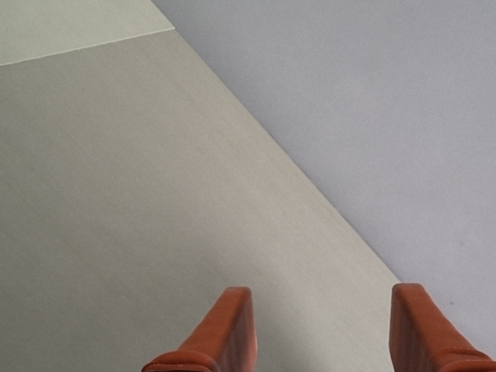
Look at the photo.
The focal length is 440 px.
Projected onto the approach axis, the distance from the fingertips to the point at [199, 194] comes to 16.1 inches.
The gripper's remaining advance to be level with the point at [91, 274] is 9.8 inches.
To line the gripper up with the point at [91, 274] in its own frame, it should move 8.4 inches left and 5.2 inches down.
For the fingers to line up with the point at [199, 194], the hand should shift 5.7 inches left.
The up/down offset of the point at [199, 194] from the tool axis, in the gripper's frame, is 4.2 inches down.
